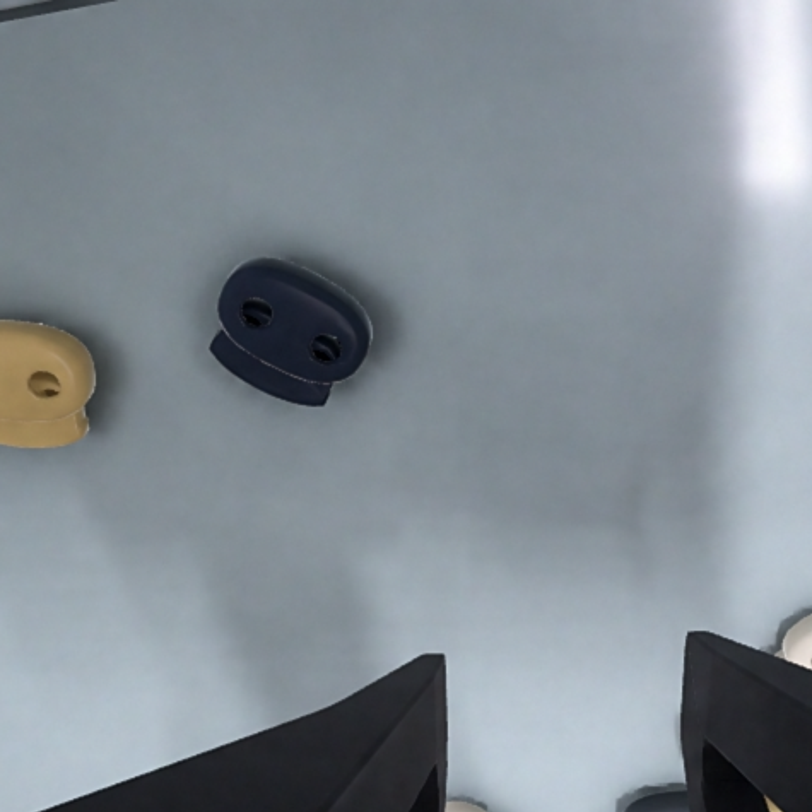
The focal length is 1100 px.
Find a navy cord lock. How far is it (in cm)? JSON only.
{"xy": [308, 356], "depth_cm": 13.9}
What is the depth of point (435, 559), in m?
0.16
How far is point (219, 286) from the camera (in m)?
0.14
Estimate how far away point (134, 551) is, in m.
0.16
